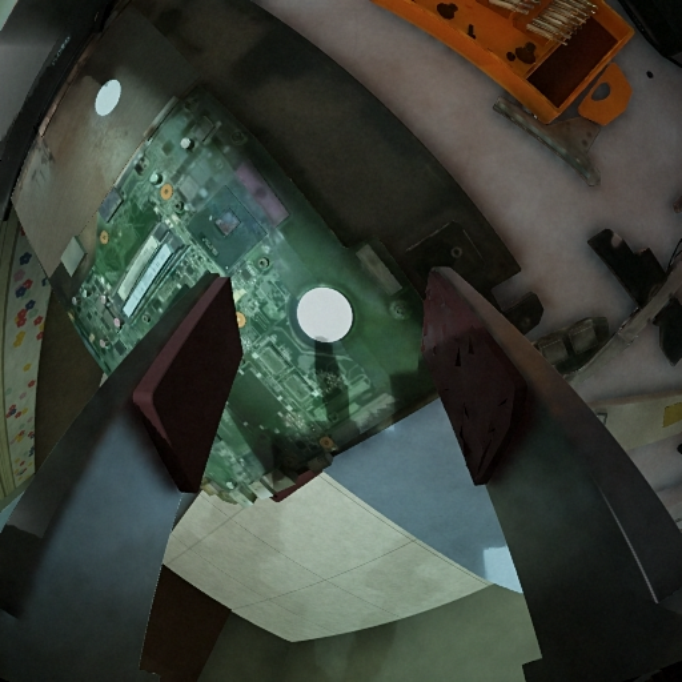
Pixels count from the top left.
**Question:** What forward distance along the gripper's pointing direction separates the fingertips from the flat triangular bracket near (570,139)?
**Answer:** About 81 mm

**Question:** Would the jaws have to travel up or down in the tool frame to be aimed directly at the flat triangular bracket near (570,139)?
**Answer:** Up

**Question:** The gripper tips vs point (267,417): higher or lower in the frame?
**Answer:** Higher

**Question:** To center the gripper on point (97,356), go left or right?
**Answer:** Left

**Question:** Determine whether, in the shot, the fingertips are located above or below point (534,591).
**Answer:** Above

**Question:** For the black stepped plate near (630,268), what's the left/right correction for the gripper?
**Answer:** Right 160 mm

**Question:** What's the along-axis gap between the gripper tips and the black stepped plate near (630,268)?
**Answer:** About 55 mm

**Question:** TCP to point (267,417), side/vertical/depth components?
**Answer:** Left 39 mm; down 108 mm; forward 78 mm

